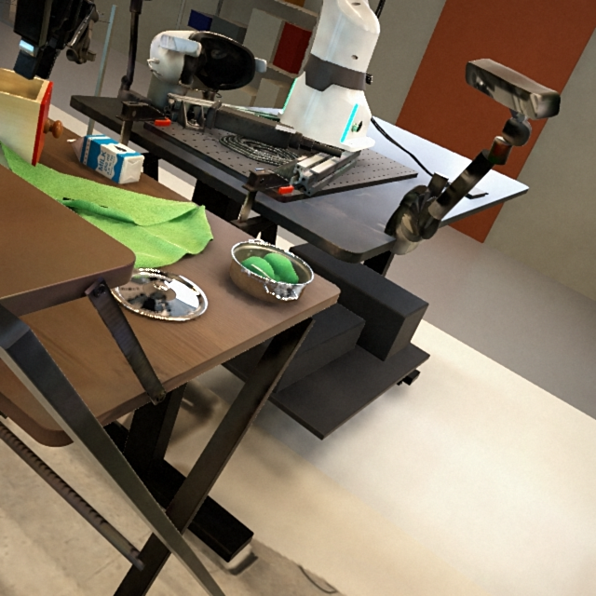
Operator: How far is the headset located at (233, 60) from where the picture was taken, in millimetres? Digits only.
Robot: 1175
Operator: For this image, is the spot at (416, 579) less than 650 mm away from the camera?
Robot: Nope.
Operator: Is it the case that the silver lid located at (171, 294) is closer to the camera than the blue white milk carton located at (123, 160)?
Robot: Yep.
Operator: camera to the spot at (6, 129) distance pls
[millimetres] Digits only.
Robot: 710
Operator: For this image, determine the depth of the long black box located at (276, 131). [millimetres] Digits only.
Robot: 1053
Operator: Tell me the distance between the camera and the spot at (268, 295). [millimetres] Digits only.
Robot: 673
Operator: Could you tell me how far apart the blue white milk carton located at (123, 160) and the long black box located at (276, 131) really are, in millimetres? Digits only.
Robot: 322
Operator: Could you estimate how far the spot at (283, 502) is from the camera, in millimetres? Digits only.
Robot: 1432
